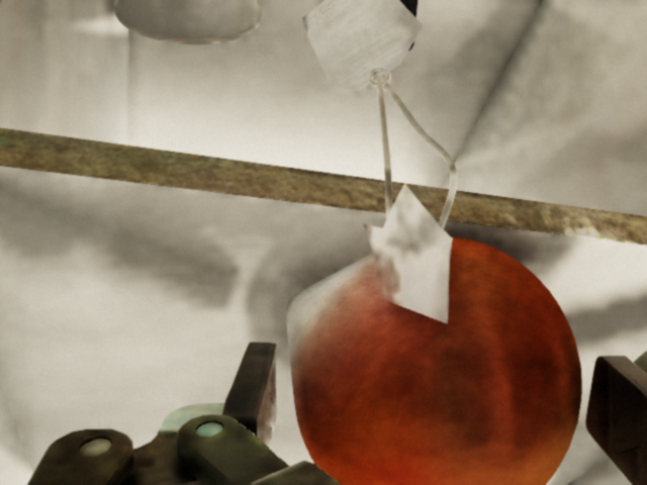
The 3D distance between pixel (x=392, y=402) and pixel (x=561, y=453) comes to 49 millimetres.
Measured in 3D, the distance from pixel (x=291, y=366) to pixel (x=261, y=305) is 32 millimetres.
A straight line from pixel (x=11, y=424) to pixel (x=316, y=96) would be 340 millimetres long.
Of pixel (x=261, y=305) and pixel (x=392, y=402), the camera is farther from pixel (x=261, y=305).
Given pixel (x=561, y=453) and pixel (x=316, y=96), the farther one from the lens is pixel (x=316, y=96).
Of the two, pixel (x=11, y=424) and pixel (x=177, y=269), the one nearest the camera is pixel (x=177, y=269).
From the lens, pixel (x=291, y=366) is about 164 millimetres away.
